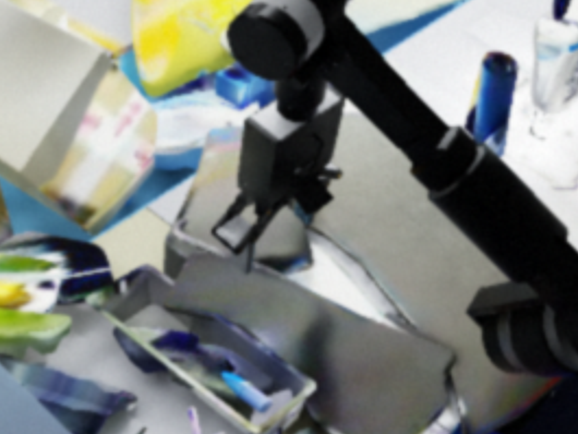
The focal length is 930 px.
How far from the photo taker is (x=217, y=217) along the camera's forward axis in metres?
1.265

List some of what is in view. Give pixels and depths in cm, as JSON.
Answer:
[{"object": "blue tapered cylinder", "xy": [489, 112], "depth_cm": 136.7}, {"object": "cardboard box", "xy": [92, 164], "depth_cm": 129.7}]

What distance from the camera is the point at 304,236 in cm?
127.4

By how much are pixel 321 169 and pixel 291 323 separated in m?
0.283

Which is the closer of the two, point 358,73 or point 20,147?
point 358,73

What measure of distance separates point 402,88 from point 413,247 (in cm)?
57.8

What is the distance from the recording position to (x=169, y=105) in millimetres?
1541

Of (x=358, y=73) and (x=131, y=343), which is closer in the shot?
(x=358, y=73)

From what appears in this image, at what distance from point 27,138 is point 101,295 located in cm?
21.9

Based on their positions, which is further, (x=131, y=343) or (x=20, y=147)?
(x=20, y=147)

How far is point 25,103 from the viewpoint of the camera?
4.090 feet

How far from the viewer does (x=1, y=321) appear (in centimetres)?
112.1

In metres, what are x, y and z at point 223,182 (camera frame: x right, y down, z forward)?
(-0.087, -0.049, 1.294)

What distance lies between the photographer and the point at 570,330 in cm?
78.4

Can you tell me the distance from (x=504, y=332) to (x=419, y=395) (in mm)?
280

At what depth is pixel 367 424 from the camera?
1096mm

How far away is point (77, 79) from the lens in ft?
4.025

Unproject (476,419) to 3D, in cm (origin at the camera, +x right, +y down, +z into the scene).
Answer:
(22.0, 23.7, 110.5)
